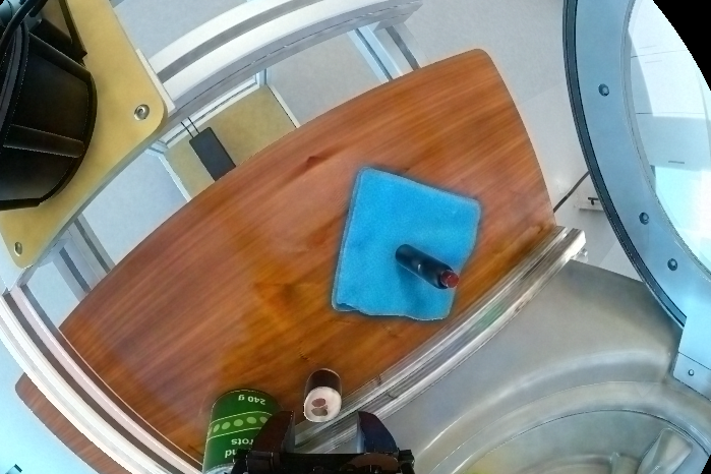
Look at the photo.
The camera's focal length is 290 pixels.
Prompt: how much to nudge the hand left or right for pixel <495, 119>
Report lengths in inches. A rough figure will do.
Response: 6 in to the right

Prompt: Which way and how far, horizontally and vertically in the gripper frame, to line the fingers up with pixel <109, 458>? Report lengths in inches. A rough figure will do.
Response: 10 in to the left, 4 in down

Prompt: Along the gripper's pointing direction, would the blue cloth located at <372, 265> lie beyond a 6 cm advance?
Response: no

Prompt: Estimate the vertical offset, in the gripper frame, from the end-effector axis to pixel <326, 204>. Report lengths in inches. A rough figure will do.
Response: 6 in up

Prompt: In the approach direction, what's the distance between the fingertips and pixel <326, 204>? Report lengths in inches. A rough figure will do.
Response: around 1 in

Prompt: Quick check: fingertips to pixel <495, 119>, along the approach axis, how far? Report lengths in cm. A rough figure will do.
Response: around 3 cm

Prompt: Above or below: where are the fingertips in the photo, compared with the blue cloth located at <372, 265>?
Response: below

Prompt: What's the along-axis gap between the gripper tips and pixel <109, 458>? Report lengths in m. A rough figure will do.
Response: around 0.03 m

